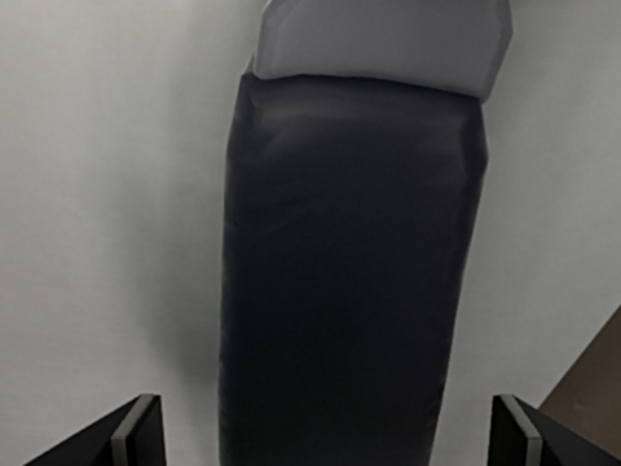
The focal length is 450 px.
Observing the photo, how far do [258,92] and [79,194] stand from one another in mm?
67

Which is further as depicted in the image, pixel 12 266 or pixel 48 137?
pixel 12 266

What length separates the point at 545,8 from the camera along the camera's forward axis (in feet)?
0.282

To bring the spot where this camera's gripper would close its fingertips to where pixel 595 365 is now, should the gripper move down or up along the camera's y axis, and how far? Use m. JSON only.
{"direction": "down", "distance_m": 0.278}

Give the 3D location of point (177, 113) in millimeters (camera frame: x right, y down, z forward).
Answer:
(-29, -26, 100)

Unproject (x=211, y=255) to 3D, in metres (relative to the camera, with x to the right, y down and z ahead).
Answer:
(-0.027, 0.006, 0.123)

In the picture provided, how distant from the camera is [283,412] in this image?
4.49 inches

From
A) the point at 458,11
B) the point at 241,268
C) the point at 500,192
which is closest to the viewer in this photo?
the point at 458,11

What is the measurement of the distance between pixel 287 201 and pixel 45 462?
81 mm

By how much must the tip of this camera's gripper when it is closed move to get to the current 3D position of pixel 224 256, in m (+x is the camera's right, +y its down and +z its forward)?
(-0.022, -0.048, -0.054)

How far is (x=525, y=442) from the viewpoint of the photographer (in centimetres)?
10.6

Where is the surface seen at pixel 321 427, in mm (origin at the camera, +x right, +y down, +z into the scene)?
(3, 51, 118)

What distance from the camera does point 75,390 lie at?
0.160 meters

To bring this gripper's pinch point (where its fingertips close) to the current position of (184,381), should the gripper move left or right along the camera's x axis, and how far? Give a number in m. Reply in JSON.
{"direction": "left", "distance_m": 0.048}

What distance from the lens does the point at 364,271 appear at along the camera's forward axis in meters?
0.087

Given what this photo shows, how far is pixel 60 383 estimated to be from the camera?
0.158m

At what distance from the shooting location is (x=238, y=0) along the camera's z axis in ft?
0.285

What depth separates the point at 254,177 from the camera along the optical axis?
76 mm

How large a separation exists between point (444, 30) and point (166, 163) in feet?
0.228

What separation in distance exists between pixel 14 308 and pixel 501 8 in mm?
146

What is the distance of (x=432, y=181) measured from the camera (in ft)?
0.246

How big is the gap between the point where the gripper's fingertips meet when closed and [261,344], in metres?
0.055

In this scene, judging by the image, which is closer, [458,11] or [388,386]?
[458,11]

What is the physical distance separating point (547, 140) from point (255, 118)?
0.231ft

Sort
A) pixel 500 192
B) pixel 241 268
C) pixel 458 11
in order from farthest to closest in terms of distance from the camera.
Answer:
pixel 500 192 > pixel 241 268 > pixel 458 11

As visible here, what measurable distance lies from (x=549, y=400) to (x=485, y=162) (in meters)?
1.420

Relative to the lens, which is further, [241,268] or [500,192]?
[500,192]
